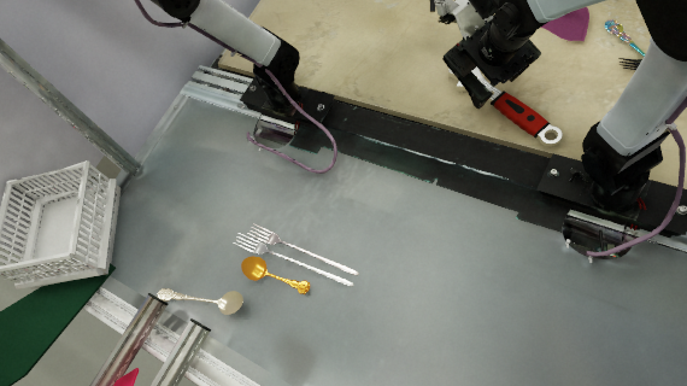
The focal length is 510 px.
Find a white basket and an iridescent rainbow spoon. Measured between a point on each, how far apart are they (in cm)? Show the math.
White basket: pixel (76, 233), depth ~ 94.2 cm
Iridescent rainbow spoon: pixel (610, 27), depth ~ 90.8 cm
Offset across the image ~ 103.7 cm
Depth offset = 94.2 - 90.8 = 3.4 cm
Distance = sqrt(offset across the image**2 + depth offset**2) = sqrt(103.7**2 + 3.4**2) = 103.8 cm
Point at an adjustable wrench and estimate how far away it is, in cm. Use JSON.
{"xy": [538, 130], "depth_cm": 85.5}
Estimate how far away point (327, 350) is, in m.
0.82
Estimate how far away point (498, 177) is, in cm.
85.4
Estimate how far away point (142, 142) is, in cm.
114.9
